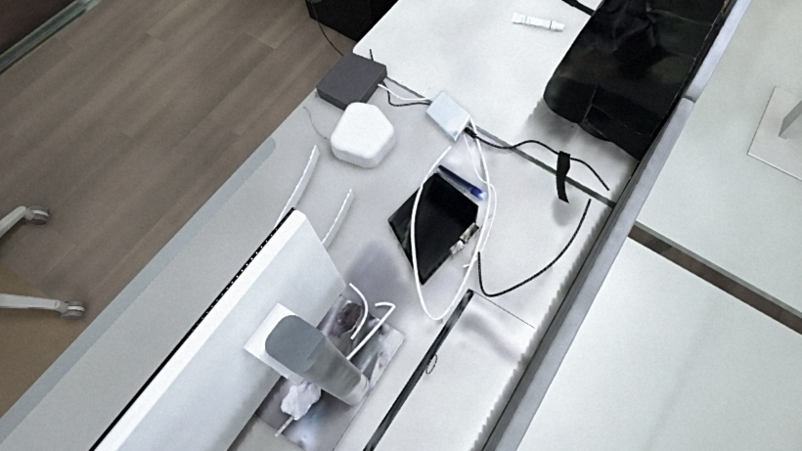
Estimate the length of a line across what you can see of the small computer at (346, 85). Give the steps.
True span ≈ 14.6 cm
Opposite edges: (333, 104), (368, 58)
Span in pixels = √((368 − 333)² + (104 − 58)²) = 58 px
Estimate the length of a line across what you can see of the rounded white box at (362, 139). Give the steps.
True span ≈ 13.7 cm
Opposite edges: (349, 162), (379, 110)
Span in pixels = √((379 − 349)² + (162 − 110)²) = 60 px
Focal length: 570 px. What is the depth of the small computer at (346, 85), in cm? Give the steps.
Depth = focal length × true span / span in pixels = 570 × 14.6 / 58 = 143.5 cm
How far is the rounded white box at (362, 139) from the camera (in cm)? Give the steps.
Depth = focal length × true span / span in pixels = 570 × 13.7 / 60 = 130.2 cm
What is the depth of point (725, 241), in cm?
127.8
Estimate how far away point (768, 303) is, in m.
1.950
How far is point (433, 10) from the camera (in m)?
1.564
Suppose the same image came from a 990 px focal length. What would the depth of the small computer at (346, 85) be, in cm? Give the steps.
Depth = focal length × true span / span in pixels = 990 × 14.6 / 58 = 249.2 cm
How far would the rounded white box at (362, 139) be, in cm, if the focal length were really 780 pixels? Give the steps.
Depth = focal length × true span / span in pixels = 780 × 13.7 / 60 = 178.1 cm
